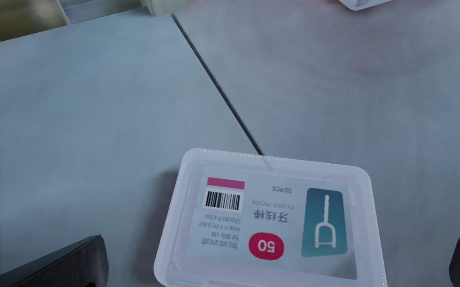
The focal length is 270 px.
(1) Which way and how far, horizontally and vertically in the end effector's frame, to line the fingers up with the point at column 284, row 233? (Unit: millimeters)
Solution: Move the gripper 7 millimeters to the right and 11 millimeters down.
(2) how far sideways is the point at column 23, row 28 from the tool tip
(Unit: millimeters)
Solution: Looks like 183 millimeters to the left.
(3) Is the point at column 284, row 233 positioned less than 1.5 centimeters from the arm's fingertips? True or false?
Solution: false
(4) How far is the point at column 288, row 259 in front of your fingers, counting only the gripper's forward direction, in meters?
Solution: About 0.018 meters along the axis.
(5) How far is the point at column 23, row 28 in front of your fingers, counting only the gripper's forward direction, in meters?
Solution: Close to 0.182 meters.
